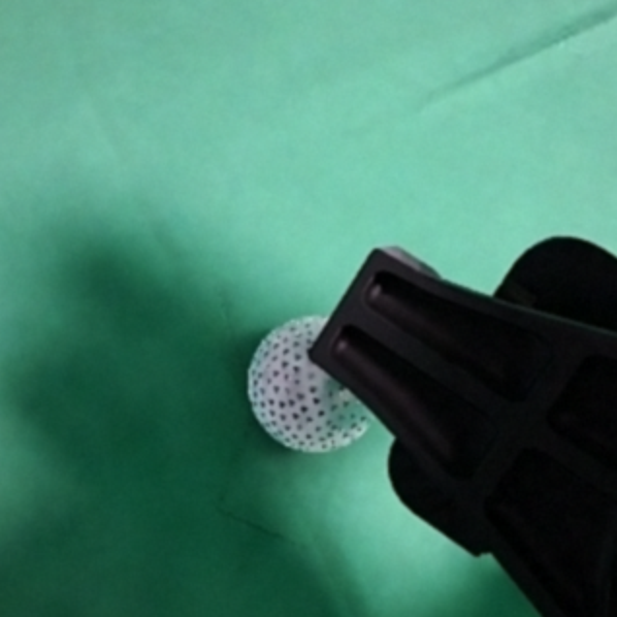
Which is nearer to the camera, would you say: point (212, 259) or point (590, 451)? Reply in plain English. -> Point (590, 451) is closer.
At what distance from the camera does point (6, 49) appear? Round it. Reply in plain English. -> 12 inches.
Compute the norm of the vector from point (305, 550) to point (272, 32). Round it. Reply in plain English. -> Just about 8 inches.
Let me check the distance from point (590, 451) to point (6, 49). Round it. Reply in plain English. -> ~11 inches
